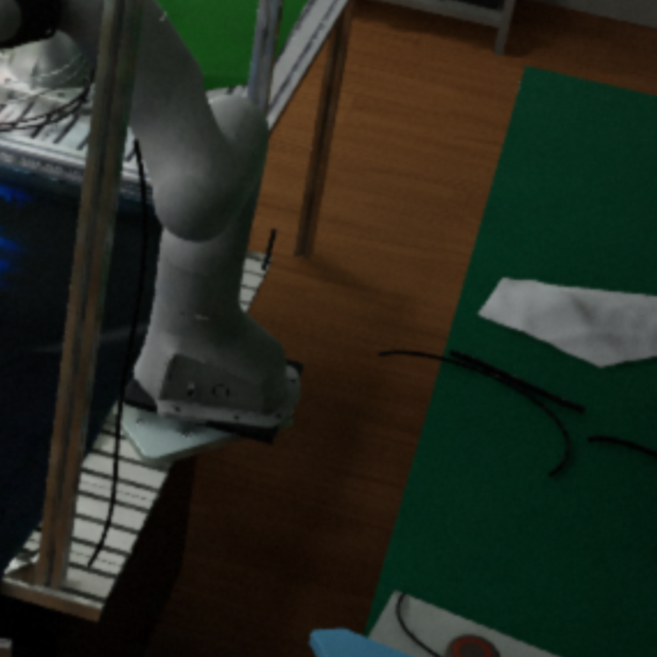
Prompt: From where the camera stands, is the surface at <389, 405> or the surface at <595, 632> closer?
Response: the surface at <595, 632>

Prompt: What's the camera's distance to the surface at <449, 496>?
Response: approx. 210 centimeters

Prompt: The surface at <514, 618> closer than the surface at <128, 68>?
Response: no

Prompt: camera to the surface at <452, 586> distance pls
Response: approx. 196 centimeters

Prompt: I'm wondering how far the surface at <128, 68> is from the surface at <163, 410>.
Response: approx. 73 centimeters

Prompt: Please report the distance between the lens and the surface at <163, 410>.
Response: approx. 210 centimeters

